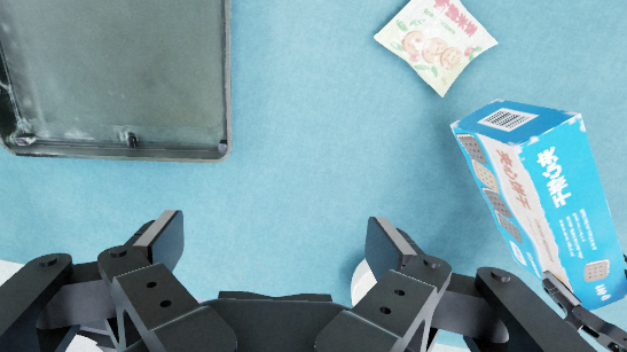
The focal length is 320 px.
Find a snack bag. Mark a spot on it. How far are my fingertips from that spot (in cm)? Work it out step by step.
Where the fingertips would meet: at (275, 227), depth ~ 15.4 cm
Snack bag: at (424, 39), depth ~ 35.4 cm
Forward = object depth - fingertip depth = 35.4 - 15.4 = 20.0 cm
Right of the fingertips ~ 16.4 cm
Down from the fingertips ~ -17.3 cm
Straight-line distance = sqrt(forward**2 + right**2 + down**2) = sqrt(20.0**2 + 16.4**2 + (-17.3)**2) = 31.1 cm
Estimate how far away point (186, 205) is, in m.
0.466
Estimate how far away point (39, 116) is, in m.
0.405
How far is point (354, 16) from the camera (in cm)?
37.2
